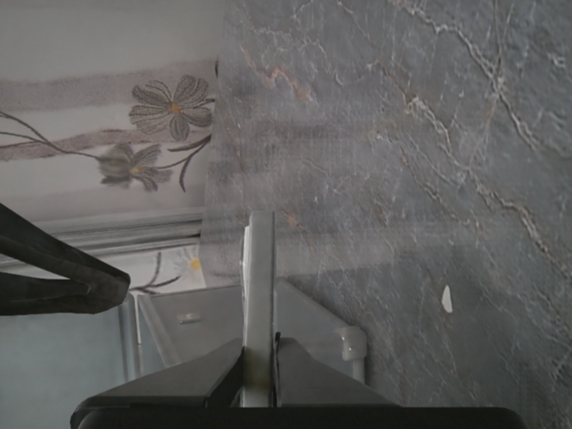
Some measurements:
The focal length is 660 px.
From where the picture was taken, the phone @ column 264, row 291 is about 6.9 inches away.
From where the picture was taken, the spot at column 510, row 75 is about 9.5 inches away.
From where the picture was taken, the spot at column 208, row 372 is about 5.0 inches away.
From where the picture was taken, the spot at column 351, row 360 is about 15.2 inches away.
From where the picture was taken, the spot at column 415, row 34 is about 11.9 inches away.
From where the picture was taken, the spot at column 188, row 264 is about 37.4 inches away.
The phone @ column 264, row 291 and the spot at column 351, row 360 sit about 8.9 inches from each other.
